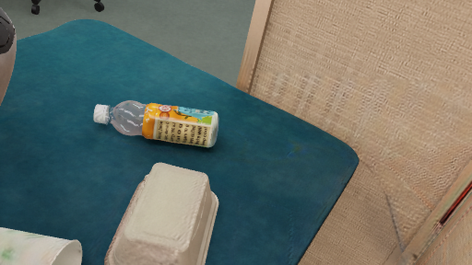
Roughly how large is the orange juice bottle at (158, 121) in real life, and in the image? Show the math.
True span ≈ 18.7 cm
Opposite edges: (106, 114), (218, 130)
Apparent span = √((218 − 106)² + (130 − 114)²) = 113 px
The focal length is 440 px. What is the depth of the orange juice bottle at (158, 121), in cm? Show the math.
Distance = focal length × true span / apparent span = 440 × 18.7 / 113 = 72.8 cm
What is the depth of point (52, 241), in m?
0.468
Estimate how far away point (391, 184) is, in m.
0.866
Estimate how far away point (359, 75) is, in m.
0.804
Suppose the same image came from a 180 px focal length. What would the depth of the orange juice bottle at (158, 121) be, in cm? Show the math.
Distance = focal length × true span / apparent span = 180 × 18.7 / 113 = 29.8 cm
